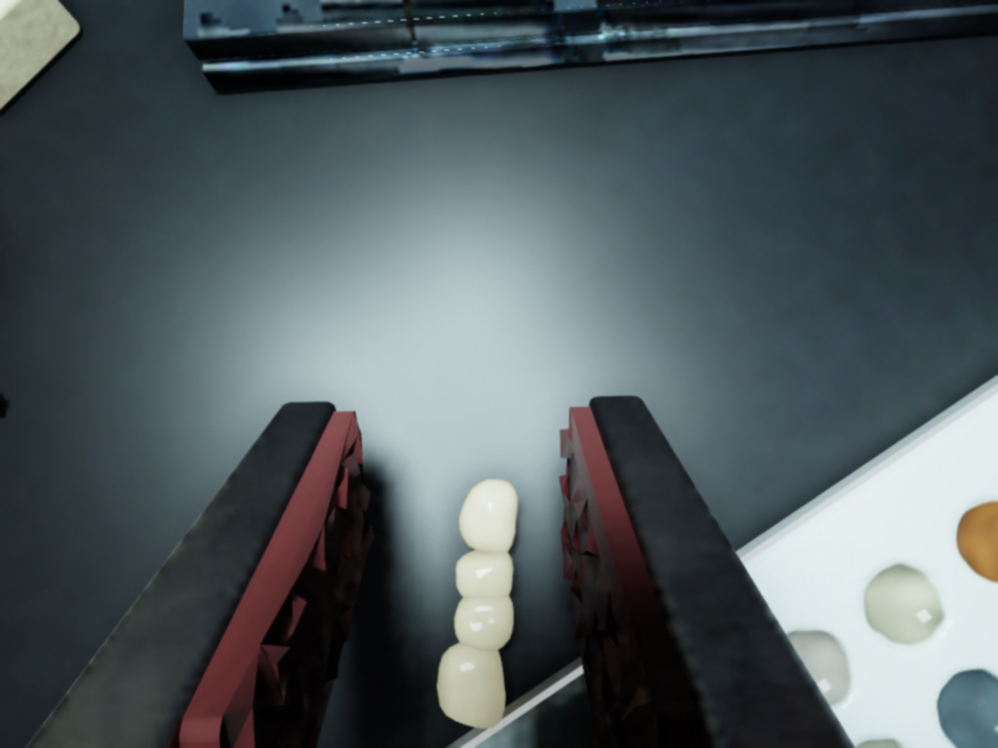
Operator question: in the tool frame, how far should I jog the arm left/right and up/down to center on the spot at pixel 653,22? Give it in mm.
25 right; 47 up
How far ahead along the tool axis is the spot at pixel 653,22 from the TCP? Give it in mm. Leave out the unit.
41
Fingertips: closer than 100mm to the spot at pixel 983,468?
Yep.
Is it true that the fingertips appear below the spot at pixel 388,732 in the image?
Nope.
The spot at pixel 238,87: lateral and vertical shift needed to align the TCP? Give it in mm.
33 left; 39 up
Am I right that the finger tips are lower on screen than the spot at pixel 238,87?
Yep.
